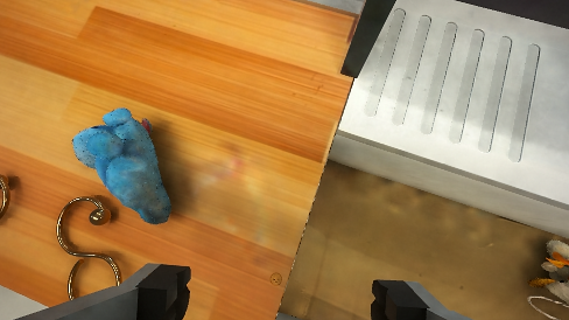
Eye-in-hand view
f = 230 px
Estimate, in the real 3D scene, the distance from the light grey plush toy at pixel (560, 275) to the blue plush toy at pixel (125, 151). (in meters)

0.371 m.

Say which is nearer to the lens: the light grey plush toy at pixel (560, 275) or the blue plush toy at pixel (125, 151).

The blue plush toy.

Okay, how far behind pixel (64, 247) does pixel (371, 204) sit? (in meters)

0.117 m.

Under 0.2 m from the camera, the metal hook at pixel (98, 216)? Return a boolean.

True

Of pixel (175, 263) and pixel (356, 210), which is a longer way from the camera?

Pixel (356, 210).

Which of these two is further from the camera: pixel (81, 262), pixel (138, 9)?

Pixel (138, 9).

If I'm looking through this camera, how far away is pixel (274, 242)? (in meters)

0.140 m.

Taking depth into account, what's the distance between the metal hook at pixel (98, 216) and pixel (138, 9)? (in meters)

0.152 m.

